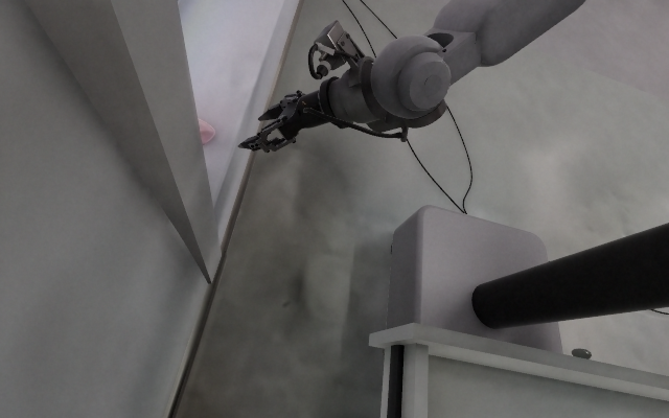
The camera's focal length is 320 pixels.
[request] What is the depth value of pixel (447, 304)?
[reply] Approximately 89.7 centimetres.
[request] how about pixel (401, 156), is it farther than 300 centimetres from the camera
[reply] No.
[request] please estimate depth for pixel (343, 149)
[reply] Approximately 136.6 centimetres.
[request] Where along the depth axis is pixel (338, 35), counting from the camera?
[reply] Approximately 39.0 centimetres.
